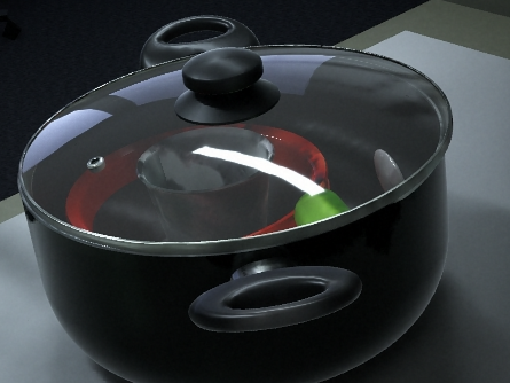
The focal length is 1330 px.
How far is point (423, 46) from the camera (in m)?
1.107
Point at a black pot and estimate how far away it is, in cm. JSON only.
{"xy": [280, 292], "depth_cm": 62.0}
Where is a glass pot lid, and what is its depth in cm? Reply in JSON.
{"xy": [265, 184], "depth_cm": 67.7}
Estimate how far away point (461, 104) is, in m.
1.001
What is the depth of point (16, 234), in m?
0.931
